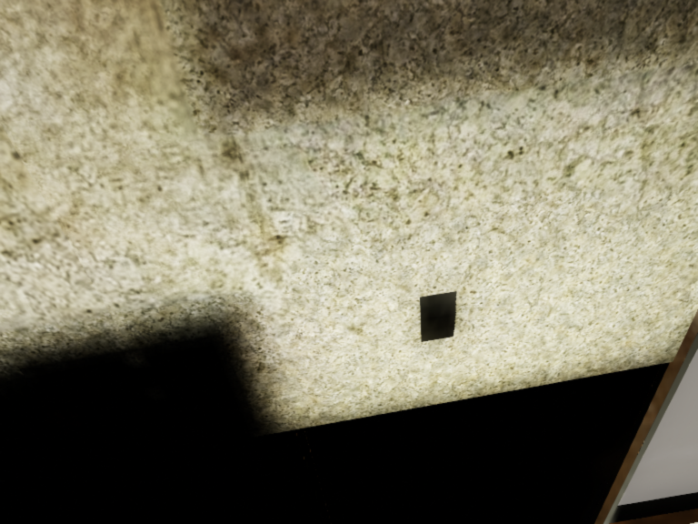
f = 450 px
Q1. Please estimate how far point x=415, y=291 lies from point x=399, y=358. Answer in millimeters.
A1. Roughly 161 mm.

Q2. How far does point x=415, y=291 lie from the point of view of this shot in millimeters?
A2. Roughly 746 mm.

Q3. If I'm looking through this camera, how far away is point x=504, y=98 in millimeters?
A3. Roughly 573 mm.

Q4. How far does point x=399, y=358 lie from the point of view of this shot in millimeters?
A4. Roughly 837 mm.

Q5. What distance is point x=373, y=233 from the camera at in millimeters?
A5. Roughly 669 mm.

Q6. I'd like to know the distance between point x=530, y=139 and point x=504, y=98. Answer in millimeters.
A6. Roughly 75 mm.

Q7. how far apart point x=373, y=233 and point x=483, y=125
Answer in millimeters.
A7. Roughly 212 mm.

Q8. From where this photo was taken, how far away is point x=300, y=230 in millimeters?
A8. Roughly 650 mm.

